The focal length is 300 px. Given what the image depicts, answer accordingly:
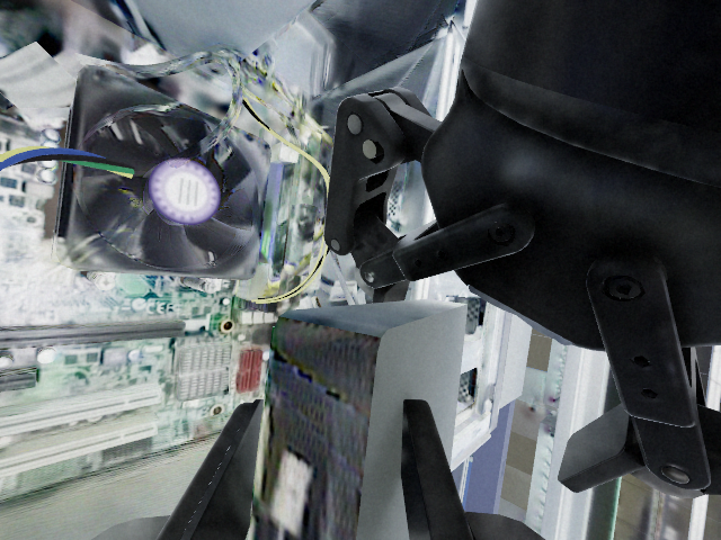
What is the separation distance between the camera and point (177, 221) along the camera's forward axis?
140 mm

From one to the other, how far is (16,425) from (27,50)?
0.166 m

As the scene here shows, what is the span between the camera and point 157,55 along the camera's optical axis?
0.587 feet

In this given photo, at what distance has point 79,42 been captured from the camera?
0.155 metres

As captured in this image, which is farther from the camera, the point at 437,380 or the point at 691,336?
the point at 437,380

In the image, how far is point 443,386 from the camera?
4.96 inches

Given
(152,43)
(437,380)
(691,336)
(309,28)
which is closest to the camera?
(691,336)

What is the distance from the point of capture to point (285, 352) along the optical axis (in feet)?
0.202

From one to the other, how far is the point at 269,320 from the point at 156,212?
12.0cm

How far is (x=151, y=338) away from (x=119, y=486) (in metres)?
0.077

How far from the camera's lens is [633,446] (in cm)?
8.6

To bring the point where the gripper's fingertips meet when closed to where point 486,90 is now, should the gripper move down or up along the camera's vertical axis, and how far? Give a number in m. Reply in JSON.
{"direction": "up", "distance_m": 0.070}

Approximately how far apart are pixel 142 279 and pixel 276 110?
0.450 ft

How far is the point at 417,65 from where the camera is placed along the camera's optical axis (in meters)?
0.214

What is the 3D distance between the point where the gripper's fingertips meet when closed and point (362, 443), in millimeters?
27

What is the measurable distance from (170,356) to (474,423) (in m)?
0.237

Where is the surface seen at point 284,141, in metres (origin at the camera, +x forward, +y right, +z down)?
(0.187, -0.048, -0.081)

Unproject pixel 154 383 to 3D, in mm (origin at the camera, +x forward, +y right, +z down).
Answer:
(194, -134, 74)

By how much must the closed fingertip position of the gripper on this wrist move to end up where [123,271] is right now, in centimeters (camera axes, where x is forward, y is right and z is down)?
(5.2, -9.6, -4.1)

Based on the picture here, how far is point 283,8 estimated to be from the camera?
14.2 centimetres

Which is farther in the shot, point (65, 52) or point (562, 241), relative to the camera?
point (65, 52)

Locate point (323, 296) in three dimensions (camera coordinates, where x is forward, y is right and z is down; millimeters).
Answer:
(312, -38, 28)

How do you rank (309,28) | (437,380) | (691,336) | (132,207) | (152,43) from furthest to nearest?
(309,28), (152,43), (132,207), (437,380), (691,336)

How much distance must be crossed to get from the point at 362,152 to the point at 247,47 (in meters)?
0.142

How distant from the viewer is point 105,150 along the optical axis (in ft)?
0.422

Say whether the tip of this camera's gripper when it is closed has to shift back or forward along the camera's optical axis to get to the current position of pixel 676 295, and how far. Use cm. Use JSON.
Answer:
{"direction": "back", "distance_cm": 1.8}

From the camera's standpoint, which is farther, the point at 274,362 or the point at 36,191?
the point at 36,191
